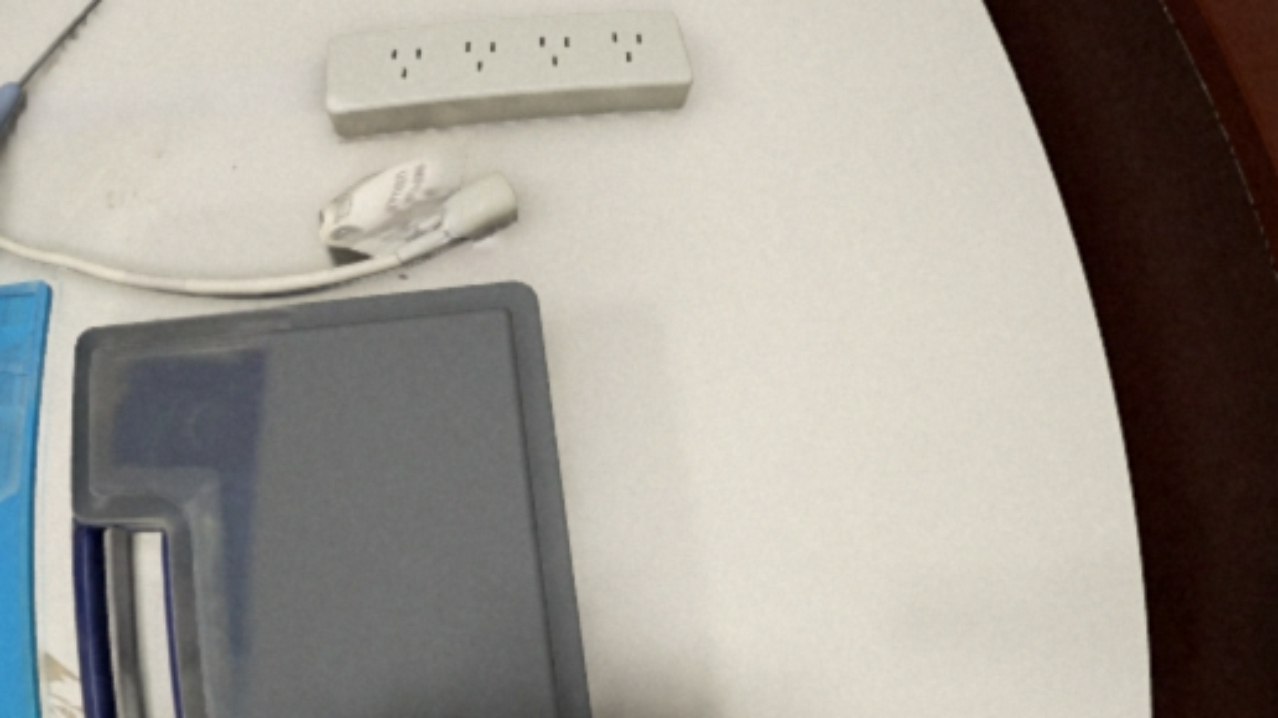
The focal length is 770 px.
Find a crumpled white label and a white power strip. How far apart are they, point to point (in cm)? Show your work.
Crumpled white label: at (407, 216), depth: about 35.3 cm
White power strip: at (484, 65), depth: about 35.4 cm
Gap in the image plane: about 8.1 cm
Depth gap = 35.4 - 35.3 = 0.1 cm
Distance = sqrt(gap in the image plane^2 + depth gap^2) = sqrt(8.1^2 + 0.1^2) = 8.1 cm
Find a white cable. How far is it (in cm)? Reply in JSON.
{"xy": [466, 206], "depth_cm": 33.5}
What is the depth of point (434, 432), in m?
0.264
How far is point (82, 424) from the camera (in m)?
0.264
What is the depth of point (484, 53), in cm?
35.6
